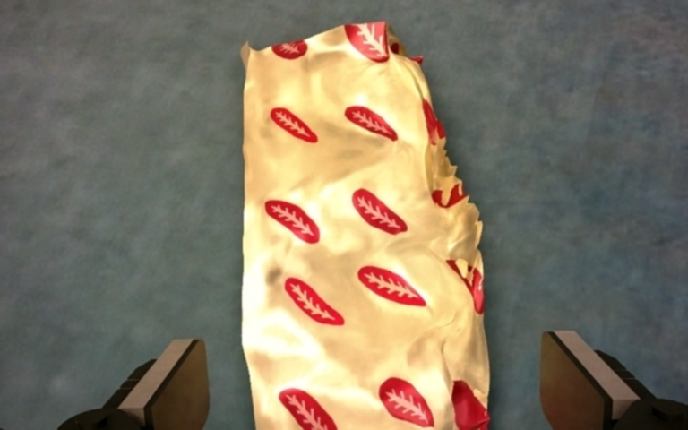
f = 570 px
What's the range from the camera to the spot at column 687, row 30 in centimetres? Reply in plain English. The z-distance from the camera to the spot at column 687, row 30 is 25.7 centimeters.
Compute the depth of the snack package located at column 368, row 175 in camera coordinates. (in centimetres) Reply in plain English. The snack package located at column 368, row 175 has a depth from the camera of 20.4 centimeters.
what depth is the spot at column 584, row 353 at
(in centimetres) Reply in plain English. The spot at column 584, row 353 lies at roughly 12.6 centimeters from the camera.
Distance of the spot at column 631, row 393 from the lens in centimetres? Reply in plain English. The scene depth at the spot at column 631, row 393 is 10.8 centimeters.
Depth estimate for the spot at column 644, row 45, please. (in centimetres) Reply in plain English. The estimated depth of the spot at column 644, row 45 from the camera is 25.4 centimeters.
